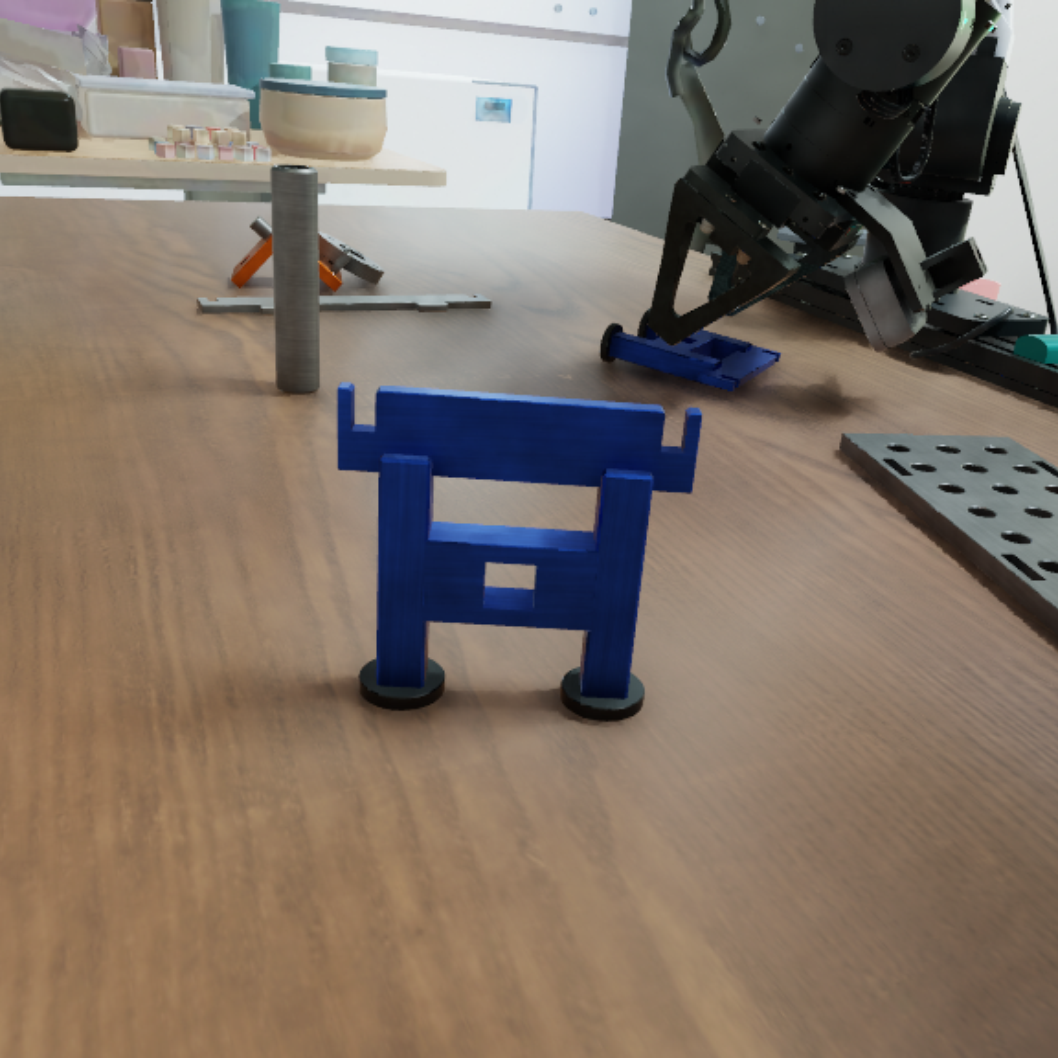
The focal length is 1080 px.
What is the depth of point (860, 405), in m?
0.569
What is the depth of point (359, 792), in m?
0.240
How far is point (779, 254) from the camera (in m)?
0.507
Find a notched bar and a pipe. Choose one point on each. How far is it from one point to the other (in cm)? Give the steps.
Notched bar: at (408, 303), depth ≈ 67.8 cm
Pipe: at (300, 348), depth ≈ 49.1 cm
Gap across the image ≈ 6.2 cm
Depth gap = 67.8 − 49.1 = 18.7 cm
Distance = √(gap across the image² + depth gap²) = √(6.2² + 18.7²) = 19.7 cm
